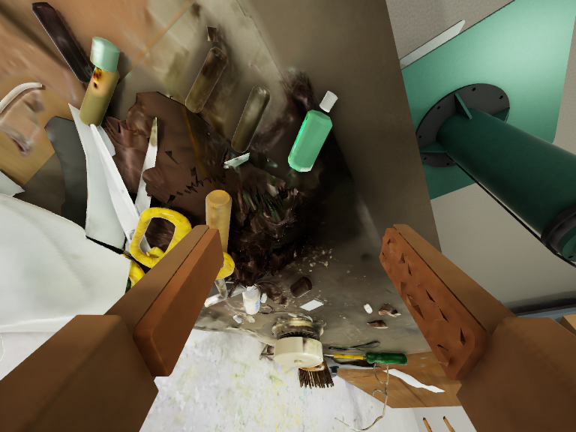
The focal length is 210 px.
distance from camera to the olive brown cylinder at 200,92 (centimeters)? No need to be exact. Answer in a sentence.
The camera depth at the olive brown cylinder at 200,92 is 16 centimetres.

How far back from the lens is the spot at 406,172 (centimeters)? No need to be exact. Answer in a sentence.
Looking through the camera, the spot at 406,172 is about 22 centimetres away.

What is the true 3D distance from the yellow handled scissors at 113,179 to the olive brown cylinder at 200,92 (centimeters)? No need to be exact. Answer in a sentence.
From the yellow handled scissors at 113,179 to the olive brown cylinder at 200,92 it is 11 centimetres.

